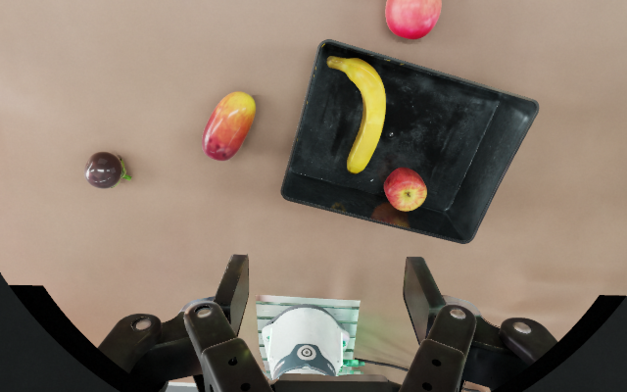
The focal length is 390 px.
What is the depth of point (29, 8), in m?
0.589
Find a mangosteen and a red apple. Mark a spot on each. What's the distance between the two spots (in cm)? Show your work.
Mangosteen: pixel (104, 170), depth ≈ 63.7 cm
Red apple: pixel (400, 185), depth ≈ 62.9 cm
Gap in the image plane ≈ 48.7 cm
Depth gap = 63.7 - 62.9 = 0.8 cm
Total distance = sqrt(gap in the image plane^2 + depth gap^2) = sqrt(48.7^2 + 0.8^2) = 48.7 cm
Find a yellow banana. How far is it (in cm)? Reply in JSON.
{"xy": [368, 88], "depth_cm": 59.5}
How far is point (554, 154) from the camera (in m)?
0.678
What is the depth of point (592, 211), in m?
0.723
